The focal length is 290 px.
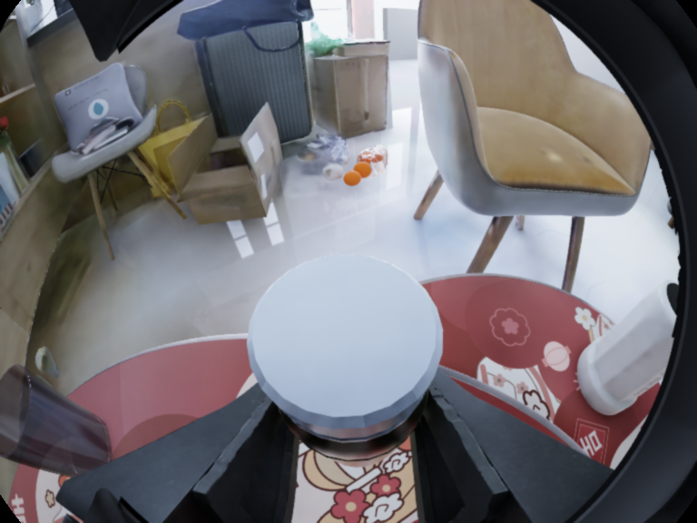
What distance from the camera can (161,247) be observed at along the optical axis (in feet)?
3.035

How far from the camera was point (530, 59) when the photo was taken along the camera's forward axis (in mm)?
540

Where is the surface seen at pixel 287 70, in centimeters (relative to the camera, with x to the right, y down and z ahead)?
(-27.9, -87.2, 109.9)

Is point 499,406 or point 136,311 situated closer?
point 499,406

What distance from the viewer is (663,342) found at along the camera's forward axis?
0.123 m

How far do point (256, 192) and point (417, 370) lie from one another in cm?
95.1

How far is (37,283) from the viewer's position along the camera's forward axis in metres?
0.532

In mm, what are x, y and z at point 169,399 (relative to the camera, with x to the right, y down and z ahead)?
(-142, 109, 180)

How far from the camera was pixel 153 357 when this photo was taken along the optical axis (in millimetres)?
205

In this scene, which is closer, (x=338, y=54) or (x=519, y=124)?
(x=519, y=124)

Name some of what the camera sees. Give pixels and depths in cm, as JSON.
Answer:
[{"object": "armchair", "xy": [506, 105], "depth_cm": 64.1}, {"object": "small bottle", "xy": [347, 356], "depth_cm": 4.1}]

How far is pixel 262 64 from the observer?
1.026 m

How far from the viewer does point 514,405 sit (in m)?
0.171

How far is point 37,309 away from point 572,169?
1.891m

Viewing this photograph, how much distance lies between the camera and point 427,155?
1231 mm

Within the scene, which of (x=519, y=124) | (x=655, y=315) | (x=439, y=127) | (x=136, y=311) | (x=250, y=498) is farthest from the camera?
(x=136, y=311)

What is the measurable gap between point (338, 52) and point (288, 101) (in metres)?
0.366

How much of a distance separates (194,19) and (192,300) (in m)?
1.046
